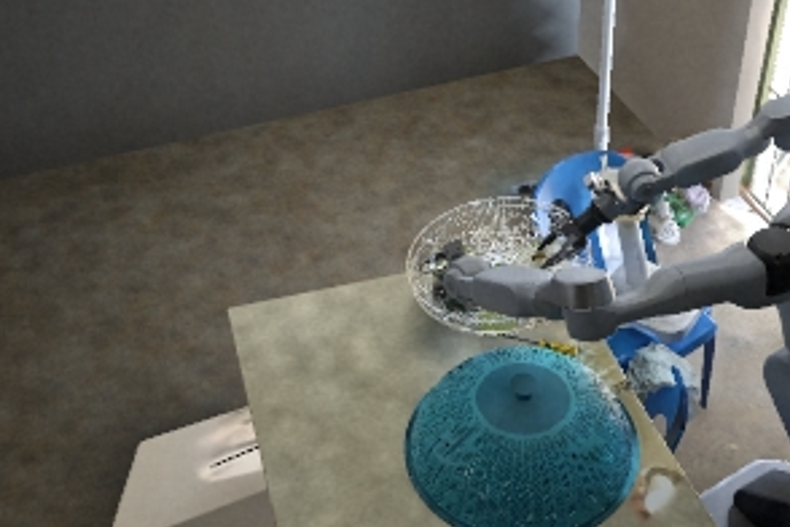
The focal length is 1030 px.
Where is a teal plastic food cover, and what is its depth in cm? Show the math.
Position in the image: (568, 436)
Endpoints: (446, 375), (597, 526)
Size in pixels = sqrt((597 - 446)**2 + (526 - 375)**2) = 214 px
True size ~ 41.5 cm
Depth = focal length * true size / size in pixels = 1030 * 41.5 / 214 = 199.7 cm
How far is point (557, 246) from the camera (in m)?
2.426
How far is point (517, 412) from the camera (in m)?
1.953
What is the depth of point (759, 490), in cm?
241.5
